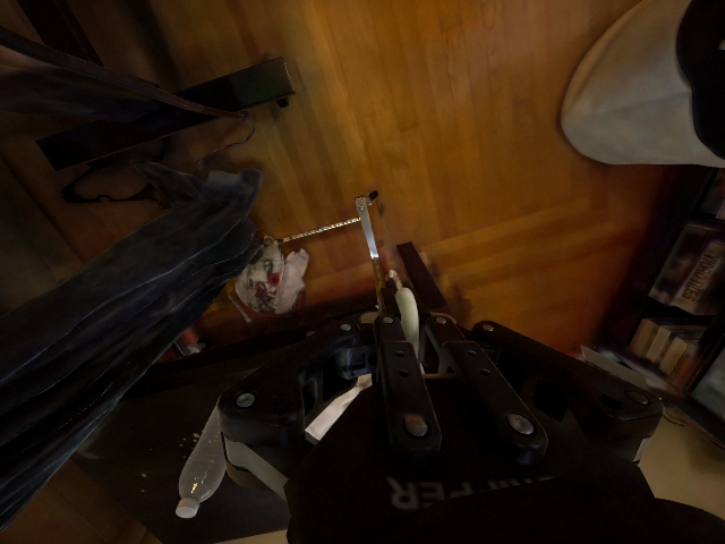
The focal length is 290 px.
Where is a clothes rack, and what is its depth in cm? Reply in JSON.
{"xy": [363, 206], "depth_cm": 77.1}
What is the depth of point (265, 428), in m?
0.073
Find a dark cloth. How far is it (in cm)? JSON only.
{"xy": [54, 387], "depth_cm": 37.0}
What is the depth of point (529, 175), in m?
0.870
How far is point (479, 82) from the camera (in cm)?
76.8
